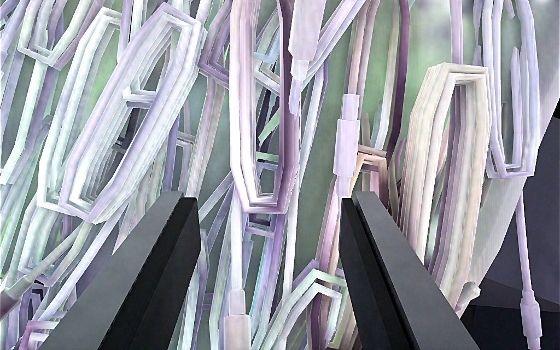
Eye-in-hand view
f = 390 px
[INFO] TCP approach distance point (60, 294) (metres): 0.039
[INFO] point (1, 52) side relative to gripper (left/right): left
[INFO] fingertip plane to point (436, 207) (metres): 0.066
[INFO] measured fingertip distance to the hank at pixel (98, 132) (metres): 0.073
[INFO] gripper lateral delta to point (60, 294) (metres; use signs: + is right): -0.074
[INFO] point (1, 52) forward separation from the jaw tips along the gripper's pointing direction (metres): 0.072
[INFO] point (436, 207) left-right relation to gripper: right
